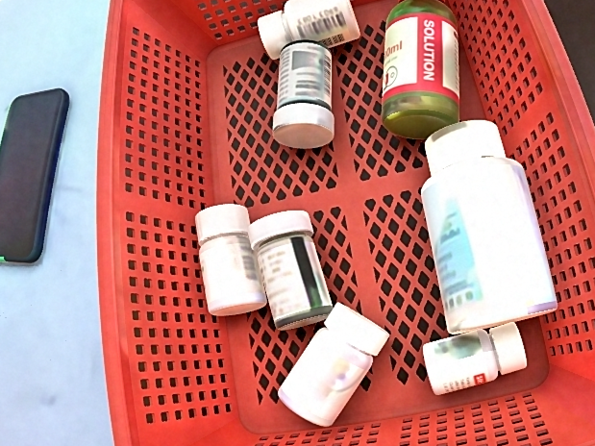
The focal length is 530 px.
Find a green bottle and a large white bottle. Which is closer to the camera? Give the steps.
Green bottle: at (411, 86), depth ≈ 25.8 cm
Large white bottle: at (486, 194), depth ≈ 22.1 cm
Depths: 22.1 < 25.8
Answer: large white bottle
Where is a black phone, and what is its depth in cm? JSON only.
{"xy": [41, 122], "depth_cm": 39.0}
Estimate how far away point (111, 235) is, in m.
0.232
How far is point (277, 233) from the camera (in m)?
0.255
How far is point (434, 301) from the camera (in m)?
0.259
